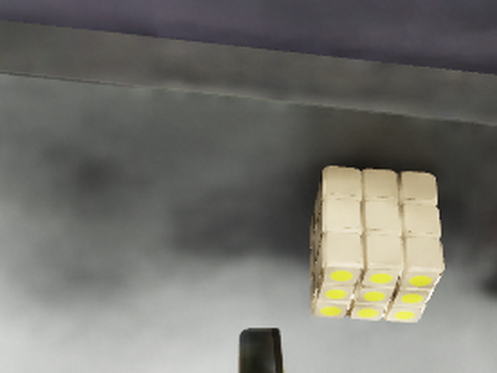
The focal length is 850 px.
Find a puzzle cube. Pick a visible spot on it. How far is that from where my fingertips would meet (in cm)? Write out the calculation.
Where the fingertips would meet: pixel (411, 368), depth ~ 16.6 cm
Puzzle cube: pixel (357, 247), depth ~ 21.4 cm
Forward = object depth - fingertip depth = 21.4 - 16.6 = 4.8 cm
Right of the fingertips ~ -0.7 cm
Down from the fingertips ~ -2.1 cm
Total distance = sqrt(forward**2 + right**2 + down**2) = sqrt(4.8**2 + (-0.7)**2 + (-2.1)**2) = 5.3 cm
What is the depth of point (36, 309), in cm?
30.7
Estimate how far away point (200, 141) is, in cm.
22.1
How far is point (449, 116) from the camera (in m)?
0.212
